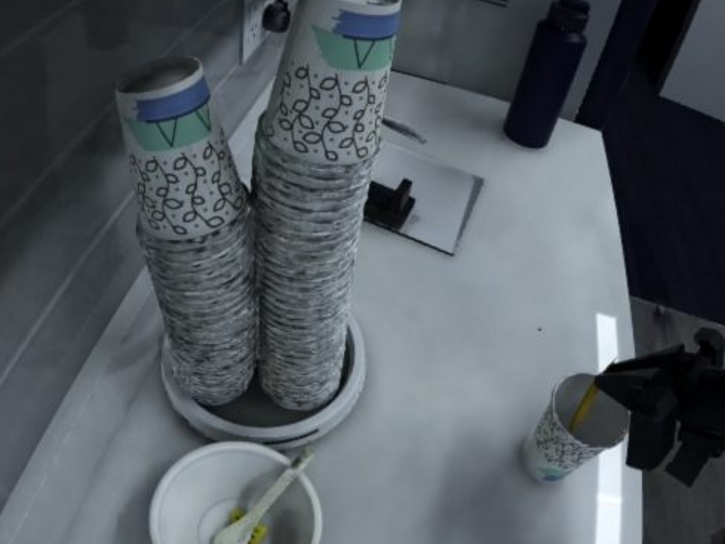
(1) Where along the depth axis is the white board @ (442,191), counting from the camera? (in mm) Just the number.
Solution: 909
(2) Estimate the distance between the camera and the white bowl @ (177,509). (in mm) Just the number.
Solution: 508
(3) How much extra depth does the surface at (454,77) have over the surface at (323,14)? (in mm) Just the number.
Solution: 843
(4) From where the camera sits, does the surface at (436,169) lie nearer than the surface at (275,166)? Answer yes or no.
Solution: no
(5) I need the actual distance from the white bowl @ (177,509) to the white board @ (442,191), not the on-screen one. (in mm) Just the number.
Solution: 609
